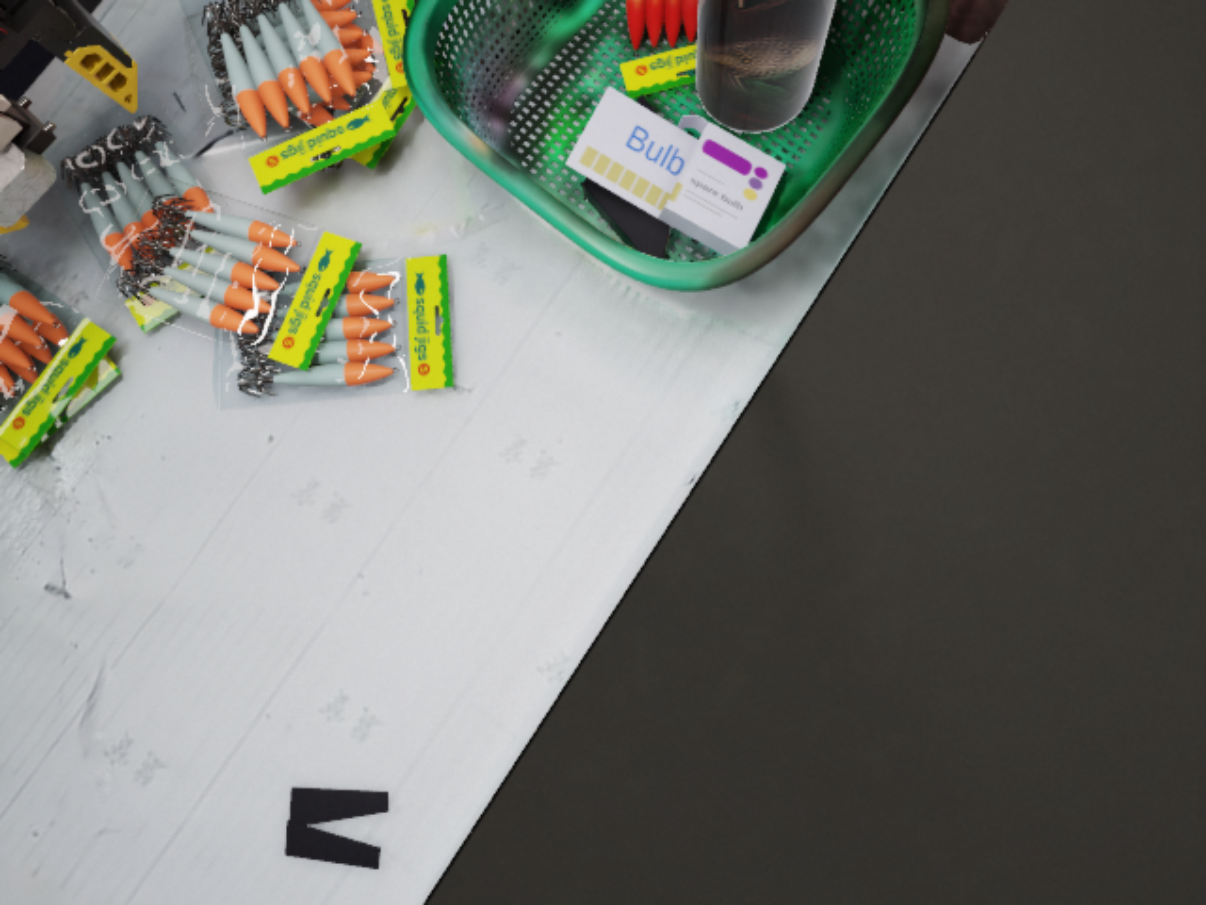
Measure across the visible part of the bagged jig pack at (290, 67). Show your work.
Real size ≈ 9.8 cm
Opposite edges: (220, 98), (356, 39)
Apparent size = √((356 − 220)² + (98 − 39)²) = 148 px
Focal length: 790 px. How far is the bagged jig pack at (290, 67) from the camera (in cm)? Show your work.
Depth = focal length × real size / apparent size = 790 × 9.8 / 148 = 52.3 cm
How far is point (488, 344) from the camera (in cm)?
54.7
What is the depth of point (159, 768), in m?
0.51
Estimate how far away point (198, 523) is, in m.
0.53
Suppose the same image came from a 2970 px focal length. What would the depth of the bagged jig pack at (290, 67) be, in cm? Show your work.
Depth = focal length × real size / apparent size = 2970 × 9.8 / 148 = 196.7 cm
